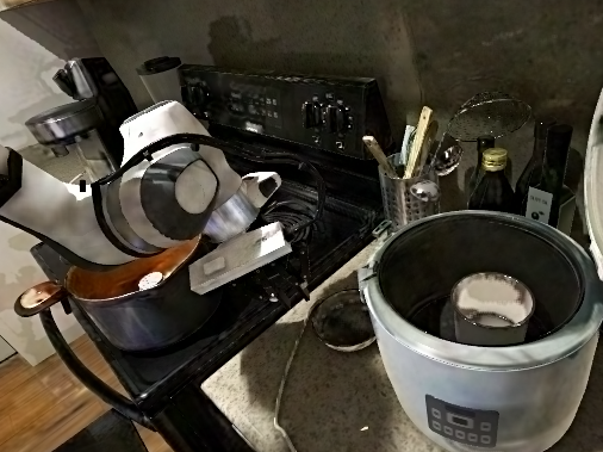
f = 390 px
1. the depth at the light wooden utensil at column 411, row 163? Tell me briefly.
The camera is 766 millimetres from the light wooden utensil at column 411, row 163.
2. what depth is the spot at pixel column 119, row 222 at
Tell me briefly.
The spot at pixel column 119, row 222 sits about 418 millimetres away.
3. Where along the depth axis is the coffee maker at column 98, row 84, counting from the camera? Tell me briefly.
Looks like 1342 millimetres.
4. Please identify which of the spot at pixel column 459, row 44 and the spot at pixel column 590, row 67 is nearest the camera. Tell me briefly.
the spot at pixel column 590, row 67
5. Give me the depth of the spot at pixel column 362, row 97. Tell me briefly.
Its depth is about 749 millimetres.
